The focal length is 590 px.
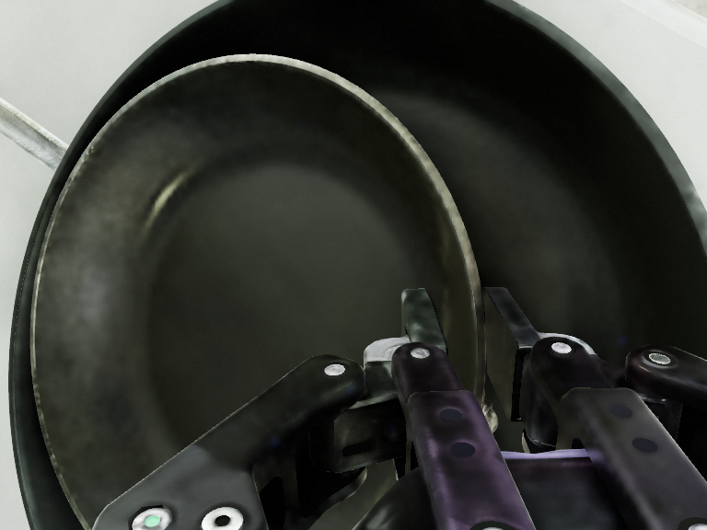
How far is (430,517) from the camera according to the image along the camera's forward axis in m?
0.082

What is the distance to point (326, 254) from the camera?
230 millimetres

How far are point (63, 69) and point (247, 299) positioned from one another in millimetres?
193

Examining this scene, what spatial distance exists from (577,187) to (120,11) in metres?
0.258

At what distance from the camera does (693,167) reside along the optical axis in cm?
18.7

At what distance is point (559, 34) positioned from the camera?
161 mm

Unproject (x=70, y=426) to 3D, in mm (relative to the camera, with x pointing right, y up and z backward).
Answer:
(-124, -71, -260)

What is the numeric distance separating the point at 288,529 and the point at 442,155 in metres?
0.151

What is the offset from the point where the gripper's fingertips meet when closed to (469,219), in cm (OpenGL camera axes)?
(1.4, 3.2, -4.1)

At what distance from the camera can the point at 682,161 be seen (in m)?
0.189

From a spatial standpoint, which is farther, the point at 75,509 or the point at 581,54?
the point at 75,509

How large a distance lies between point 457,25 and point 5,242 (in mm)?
290

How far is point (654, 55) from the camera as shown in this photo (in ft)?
0.640

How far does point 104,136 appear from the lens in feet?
0.805

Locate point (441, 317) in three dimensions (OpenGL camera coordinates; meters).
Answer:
(0.030, -0.018, -0.203)

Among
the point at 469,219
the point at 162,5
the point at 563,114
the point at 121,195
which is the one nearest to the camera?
the point at 563,114

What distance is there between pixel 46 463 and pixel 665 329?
0.816 feet

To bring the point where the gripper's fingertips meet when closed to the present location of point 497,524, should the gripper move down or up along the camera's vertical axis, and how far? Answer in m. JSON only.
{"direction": "down", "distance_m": 0.017}

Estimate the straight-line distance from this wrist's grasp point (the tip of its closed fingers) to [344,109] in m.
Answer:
0.084

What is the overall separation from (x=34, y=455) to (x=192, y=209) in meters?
0.125

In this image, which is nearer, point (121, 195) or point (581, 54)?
point (581, 54)

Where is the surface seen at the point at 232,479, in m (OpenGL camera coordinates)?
(-0.018, -0.032, -0.089)

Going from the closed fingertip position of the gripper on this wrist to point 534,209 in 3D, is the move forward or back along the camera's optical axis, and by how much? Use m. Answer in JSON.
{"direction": "forward", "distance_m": 0.031}

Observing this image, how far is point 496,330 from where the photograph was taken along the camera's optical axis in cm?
15.3

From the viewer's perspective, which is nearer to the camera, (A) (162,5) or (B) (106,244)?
(B) (106,244)

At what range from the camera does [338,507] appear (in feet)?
0.728

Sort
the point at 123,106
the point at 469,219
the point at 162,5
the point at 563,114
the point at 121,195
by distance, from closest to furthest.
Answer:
the point at 563,114 → the point at 469,219 → the point at 123,106 → the point at 121,195 → the point at 162,5
